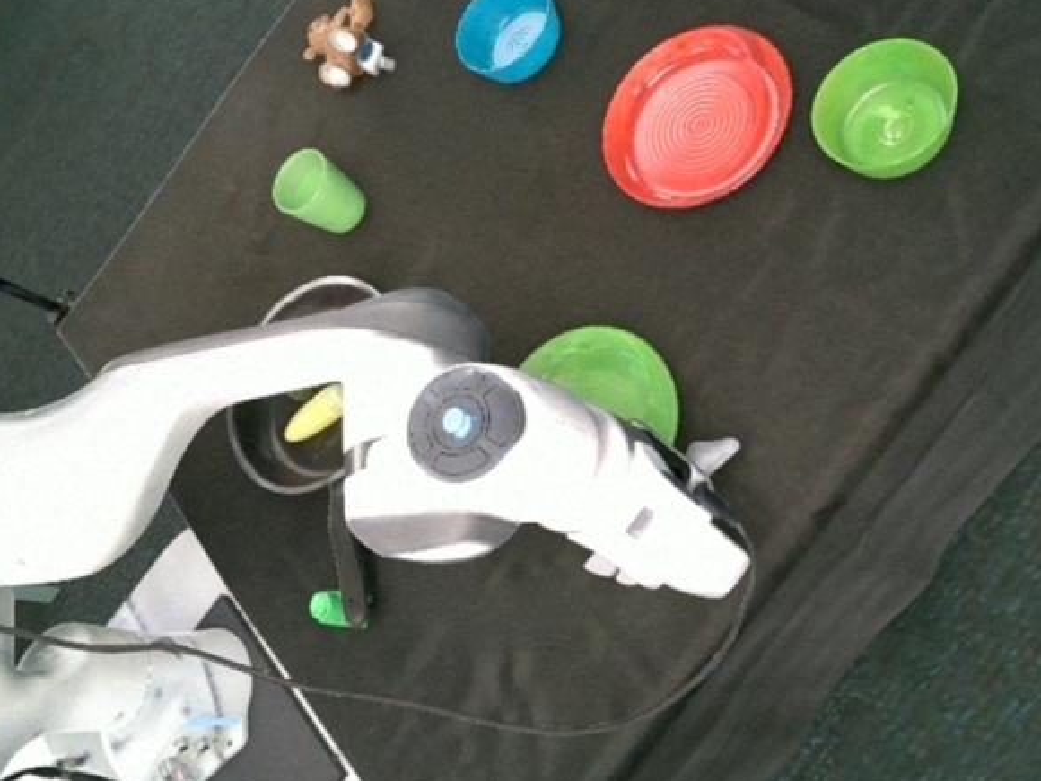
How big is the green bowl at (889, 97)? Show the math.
Real size ≈ 11.3 cm
Edge pixels: (813, 108), (954, 108)
Size in pixels = 954 - 813 = 141 px
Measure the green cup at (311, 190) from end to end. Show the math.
Real size ≈ 10.0 cm
Edge pixels: (283, 164), (351, 228)
Size in pixels = √((351 - 283)² + (228 - 164)²) = 93 px
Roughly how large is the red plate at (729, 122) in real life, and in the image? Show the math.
Real size ≈ 18.8 cm
Edge pixels: (624, 190), (771, 43)
Size in pixels = √((771 - 624)² + (190 - 43)²) = 208 px
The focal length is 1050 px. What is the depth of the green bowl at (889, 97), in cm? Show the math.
Distance = focal length × real size / size in pixels = 1050 × 11.3 / 141 = 84.1 cm
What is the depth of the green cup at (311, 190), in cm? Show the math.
Distance = focal length × real size / size in pixels = 1050 × 10.0 / 93 = 112.9 cm
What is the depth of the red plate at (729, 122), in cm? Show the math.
Distance = focal length × real size / size in pixels = 1050 × 18.8 / 208 = 94.9 cm
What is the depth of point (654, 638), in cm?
87.6
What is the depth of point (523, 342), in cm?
103.1
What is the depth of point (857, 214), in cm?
89.2
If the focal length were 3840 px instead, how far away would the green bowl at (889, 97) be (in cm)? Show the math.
Distance = focal length × real size / size in pixels = 3840 × 11.3 / 141 = 307.7 cm
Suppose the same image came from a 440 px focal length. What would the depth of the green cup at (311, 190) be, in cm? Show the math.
Distance = focal length × real size / size in pixels = 440 × 10.0 / 93 = 47.3 cm
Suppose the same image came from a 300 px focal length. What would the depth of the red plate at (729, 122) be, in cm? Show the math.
Distance = focal length × real size / size in pixels = 300 × 18.8 / 208 = 27.1 cm
